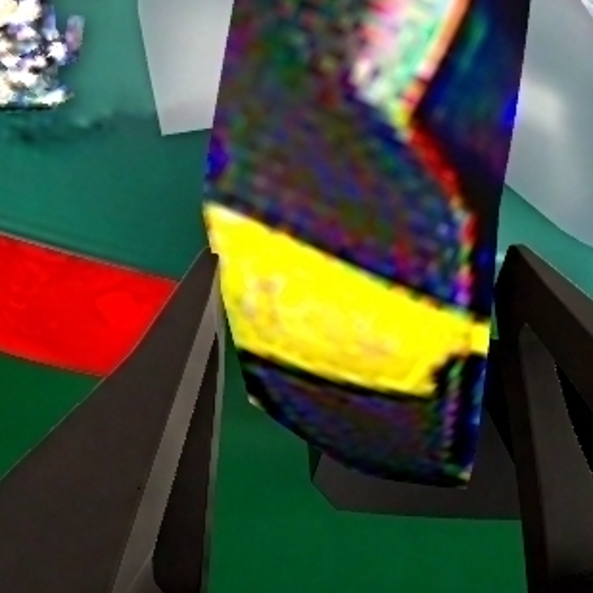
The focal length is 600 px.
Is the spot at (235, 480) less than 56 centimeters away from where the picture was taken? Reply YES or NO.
NO
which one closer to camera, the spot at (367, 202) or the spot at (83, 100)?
spot at (367, 202)
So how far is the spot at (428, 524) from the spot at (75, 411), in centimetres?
146.9
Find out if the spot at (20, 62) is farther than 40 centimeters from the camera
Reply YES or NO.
NO
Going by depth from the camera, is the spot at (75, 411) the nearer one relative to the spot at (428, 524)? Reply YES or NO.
YES
